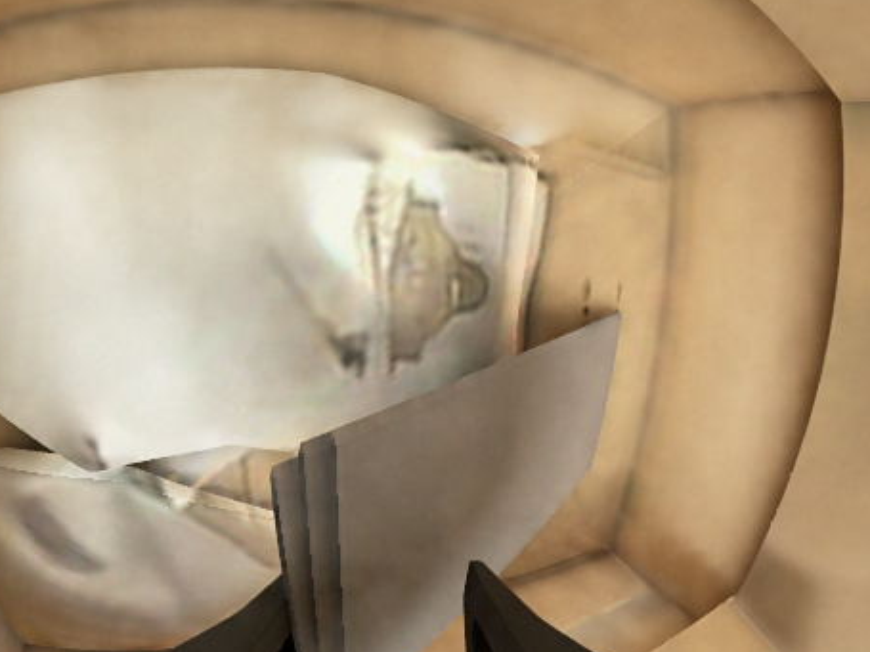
Image vertical correction to aim the gripper at pixel x=259, y=194:
up
remaining stroke from the gripper tips to pixel x=259, y=194:
2 in
pixel x=259, y=194 left-right relation to gripper:
left
